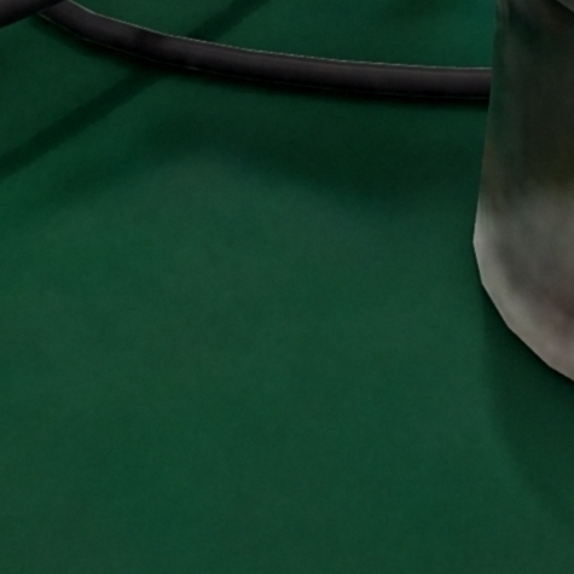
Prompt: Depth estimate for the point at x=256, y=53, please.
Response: The point at x=256, y=53 sits about 8.3 inches away.

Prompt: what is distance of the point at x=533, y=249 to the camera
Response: Maybe 6.3 inches.

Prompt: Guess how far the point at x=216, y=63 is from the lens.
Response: It's 8.3 inches away.

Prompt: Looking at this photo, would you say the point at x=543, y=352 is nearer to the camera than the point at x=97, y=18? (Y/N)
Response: Y

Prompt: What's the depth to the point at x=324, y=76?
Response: About 8.2 inches.

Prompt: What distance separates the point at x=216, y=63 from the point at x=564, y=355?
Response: 3.2 inches or so.

